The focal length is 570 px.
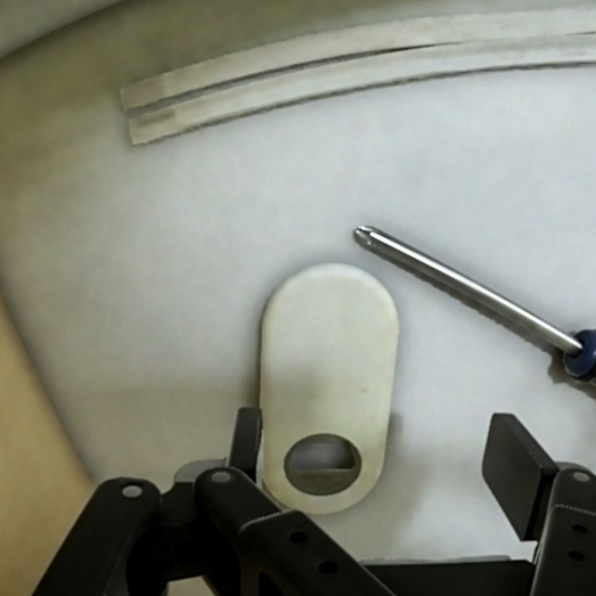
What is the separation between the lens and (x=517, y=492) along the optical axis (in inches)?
5.35

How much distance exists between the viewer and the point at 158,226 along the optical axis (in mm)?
204

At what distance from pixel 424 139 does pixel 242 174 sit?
0.219 ft

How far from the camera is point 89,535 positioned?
0.298 feet

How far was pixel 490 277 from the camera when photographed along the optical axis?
215mm

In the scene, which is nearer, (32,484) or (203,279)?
(32,484)

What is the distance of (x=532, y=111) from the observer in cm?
20.1

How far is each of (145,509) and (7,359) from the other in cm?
12.4

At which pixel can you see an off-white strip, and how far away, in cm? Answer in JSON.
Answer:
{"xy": [405, 31], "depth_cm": 19.0}

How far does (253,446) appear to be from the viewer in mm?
132

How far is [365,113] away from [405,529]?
0.576 feet

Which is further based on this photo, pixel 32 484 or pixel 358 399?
pixel 358 399

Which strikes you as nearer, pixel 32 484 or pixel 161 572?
pixel 161 572

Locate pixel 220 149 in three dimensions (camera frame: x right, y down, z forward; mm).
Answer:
(-27, -53, 200)

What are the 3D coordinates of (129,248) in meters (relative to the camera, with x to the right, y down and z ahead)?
(-0.062, -0.019, 0.205)

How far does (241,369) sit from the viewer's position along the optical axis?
8.57 inches

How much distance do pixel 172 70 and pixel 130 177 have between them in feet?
0.136

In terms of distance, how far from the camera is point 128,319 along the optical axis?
211mm
